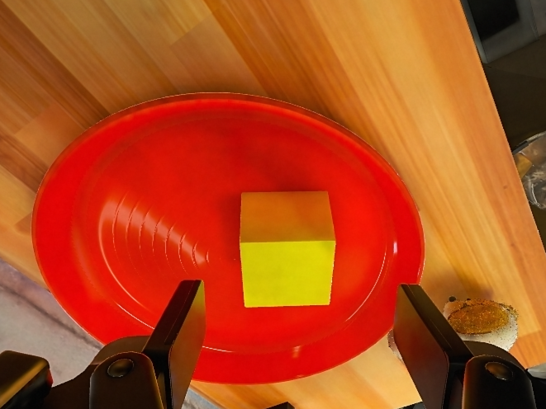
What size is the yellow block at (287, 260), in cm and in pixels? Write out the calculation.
True size ≈ 5.3 cm
Endpoints: (286, 192), (289, 305)
Size in the image = √((289 - 286)² + (305 - 192)²) = 113 px
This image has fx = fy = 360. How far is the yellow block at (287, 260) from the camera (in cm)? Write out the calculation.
Distance = focal length · true size / size in the image = 360 · 5.3 / 113 = 16.9 cm
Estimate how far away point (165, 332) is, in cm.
8.8
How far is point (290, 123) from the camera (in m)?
0.146
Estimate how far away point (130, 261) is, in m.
0.191
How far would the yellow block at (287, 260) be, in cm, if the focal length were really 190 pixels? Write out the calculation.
Distance = focal length · true size / size in the image = 190 · 5.3 / 113 = 8.9 cm
